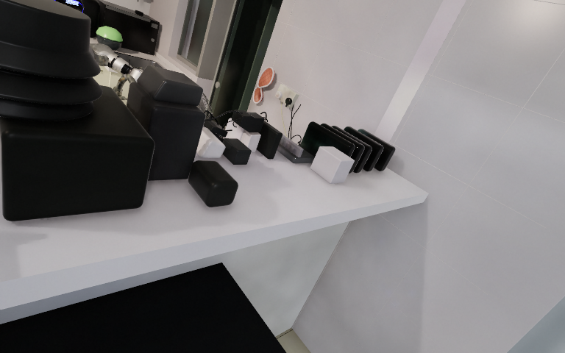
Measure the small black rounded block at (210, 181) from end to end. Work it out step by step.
Real span ~ 10.5 cm
Edge pixels: (193, 163), (230, 203)
Span in pixels = sqrt((230 - 193)**2 + (203 - 163)**2) = 54 px
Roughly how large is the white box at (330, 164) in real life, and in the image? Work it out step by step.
Real span ~ 11.1 cm
Edge pixels: (314, 156), (348, 173)
Span in pixels = sqrt((348 - 314)**2 + (173 - 156)**2) = 38 px
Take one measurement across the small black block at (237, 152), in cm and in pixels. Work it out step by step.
Real span ~ 8.4 cm
Edge pixels: (223, 141), (247, 161)
Span in pixels = sqrt((247 - 223)**2 + (161 - 141)**2) = 31 px
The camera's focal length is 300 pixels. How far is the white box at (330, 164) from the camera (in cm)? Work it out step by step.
Distance = focal length * real span / span in pixels = 300 * 11.1 / 38 = 87.6 cm
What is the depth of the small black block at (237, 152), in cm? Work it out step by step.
Distance = focal length * real span / span in pixels = 300 * 8.4 / 31 = 81.3 cm
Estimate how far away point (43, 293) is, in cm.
34.4
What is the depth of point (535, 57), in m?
0.931
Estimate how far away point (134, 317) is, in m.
0.689
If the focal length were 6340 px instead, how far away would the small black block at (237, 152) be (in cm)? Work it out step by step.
Distance = focal length * real span / span in pixels = 6340 * 8.4 / 31 = 1717.9 cm
